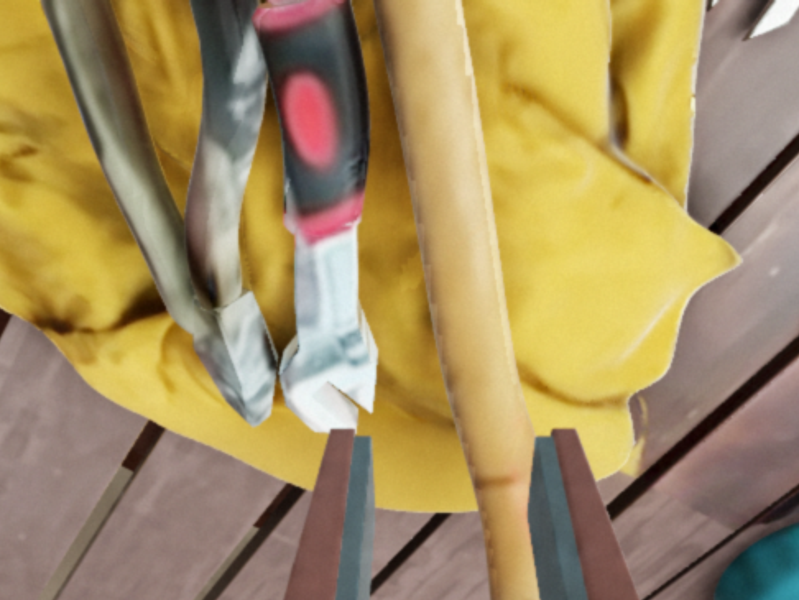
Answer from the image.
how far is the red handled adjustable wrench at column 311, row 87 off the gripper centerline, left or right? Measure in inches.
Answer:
left by 1.3in
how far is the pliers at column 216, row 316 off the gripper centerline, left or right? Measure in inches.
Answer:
left by 2.7in
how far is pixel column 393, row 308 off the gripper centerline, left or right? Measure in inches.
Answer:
left by 0.6in
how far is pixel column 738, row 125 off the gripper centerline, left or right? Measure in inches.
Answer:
right by 4.3in
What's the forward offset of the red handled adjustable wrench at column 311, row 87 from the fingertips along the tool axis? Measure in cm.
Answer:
approx. 10.0cm
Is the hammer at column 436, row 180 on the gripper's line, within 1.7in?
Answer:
yes
